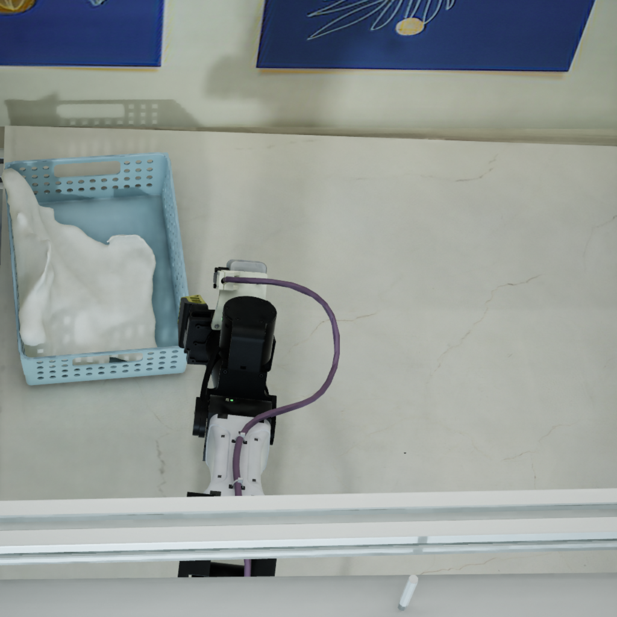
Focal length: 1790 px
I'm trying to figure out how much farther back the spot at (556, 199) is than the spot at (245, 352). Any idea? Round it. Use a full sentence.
From the camera, the spot at (556, 199) is more distant than the spot at (245, 352) by 0.6 m.
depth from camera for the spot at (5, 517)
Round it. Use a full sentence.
The camera depth at the spot at (5, 517) is 1.1 m.
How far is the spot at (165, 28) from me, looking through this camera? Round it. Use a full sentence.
In camera coordinates, the spot at (165, 28) has a depth of 2.3 m.
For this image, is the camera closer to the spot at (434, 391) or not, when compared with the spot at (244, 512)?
No.
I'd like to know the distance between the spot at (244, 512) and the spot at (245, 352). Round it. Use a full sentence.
The spot at (244, 512) and the spot at (245, 352) sit about 0.8 m from each other.
